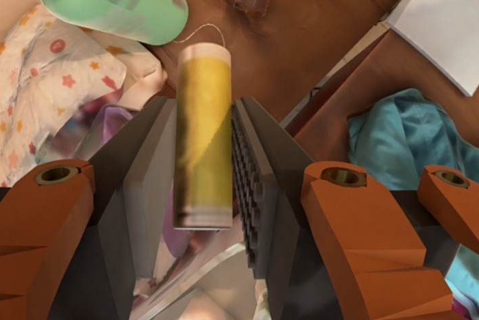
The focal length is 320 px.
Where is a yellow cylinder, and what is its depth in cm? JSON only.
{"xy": [202, 201], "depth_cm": 9.3}
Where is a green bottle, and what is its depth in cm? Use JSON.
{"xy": [143, 3], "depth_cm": 19.7}
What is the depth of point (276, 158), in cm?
5.6
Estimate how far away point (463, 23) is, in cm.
18.1
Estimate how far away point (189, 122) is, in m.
0.098
